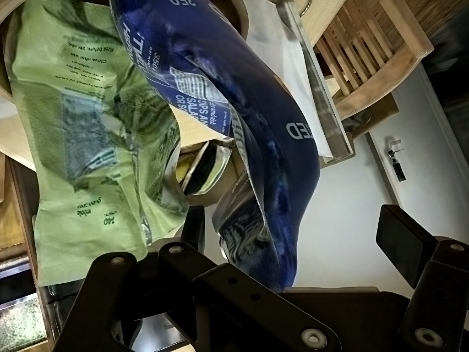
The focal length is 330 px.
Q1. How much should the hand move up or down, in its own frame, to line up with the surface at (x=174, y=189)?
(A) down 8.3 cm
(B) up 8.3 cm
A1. A

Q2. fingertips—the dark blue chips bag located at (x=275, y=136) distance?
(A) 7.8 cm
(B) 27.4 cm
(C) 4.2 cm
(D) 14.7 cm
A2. A

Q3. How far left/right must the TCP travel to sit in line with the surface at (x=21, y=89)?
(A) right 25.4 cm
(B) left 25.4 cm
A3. B

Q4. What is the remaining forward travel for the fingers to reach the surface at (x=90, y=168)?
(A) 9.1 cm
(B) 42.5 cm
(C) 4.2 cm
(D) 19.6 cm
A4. D

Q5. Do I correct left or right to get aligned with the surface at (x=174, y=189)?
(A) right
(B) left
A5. B

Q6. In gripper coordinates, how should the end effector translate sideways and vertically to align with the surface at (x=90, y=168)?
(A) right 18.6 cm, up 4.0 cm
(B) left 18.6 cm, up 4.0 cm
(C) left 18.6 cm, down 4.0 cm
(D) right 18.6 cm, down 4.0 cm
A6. C

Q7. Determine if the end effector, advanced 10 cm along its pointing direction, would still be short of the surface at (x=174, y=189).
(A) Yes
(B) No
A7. A

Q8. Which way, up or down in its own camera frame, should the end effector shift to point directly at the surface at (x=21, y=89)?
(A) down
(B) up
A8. B

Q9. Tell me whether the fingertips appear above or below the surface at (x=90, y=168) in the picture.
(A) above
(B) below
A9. B

